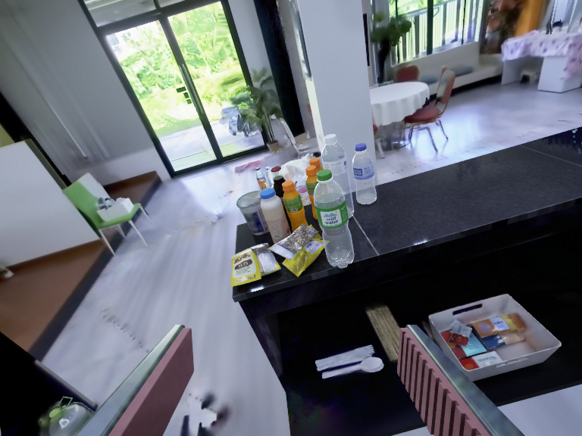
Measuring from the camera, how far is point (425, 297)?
3.218 feet

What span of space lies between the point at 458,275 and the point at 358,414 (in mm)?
611

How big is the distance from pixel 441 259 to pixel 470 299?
375 millimetres

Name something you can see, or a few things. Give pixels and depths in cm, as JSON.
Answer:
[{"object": "green capped clear water bottle", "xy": [331, 194], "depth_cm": 53.4}, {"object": "blue beige packet", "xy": [514, 336], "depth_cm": 78.6}, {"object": "white snack basket", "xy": [502, 304], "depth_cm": 83.9}, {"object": "blue capped clear water bottle", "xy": [364, 189], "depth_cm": 80.5}, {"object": "yellow snack packet", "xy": [250, 267], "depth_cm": 67.4}]

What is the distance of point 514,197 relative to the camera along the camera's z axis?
69.5cm

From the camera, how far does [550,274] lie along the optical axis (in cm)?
93.5

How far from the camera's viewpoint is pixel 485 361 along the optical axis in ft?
2.452

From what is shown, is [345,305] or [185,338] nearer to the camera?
[185,338]

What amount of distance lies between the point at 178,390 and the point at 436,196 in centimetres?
83.1

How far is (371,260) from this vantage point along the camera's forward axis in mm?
649

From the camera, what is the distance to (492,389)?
2.332 feet

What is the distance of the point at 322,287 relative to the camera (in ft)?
2.246

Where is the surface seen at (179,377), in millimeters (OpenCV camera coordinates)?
(-39, 56, 96)

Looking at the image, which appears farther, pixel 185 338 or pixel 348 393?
pixel 348 393

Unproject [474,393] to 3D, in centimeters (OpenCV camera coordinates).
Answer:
(4.9, 4.7, 7.4)

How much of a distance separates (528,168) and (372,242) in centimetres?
52.2

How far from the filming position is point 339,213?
554 mm

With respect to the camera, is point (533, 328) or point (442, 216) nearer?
point (442, 216)
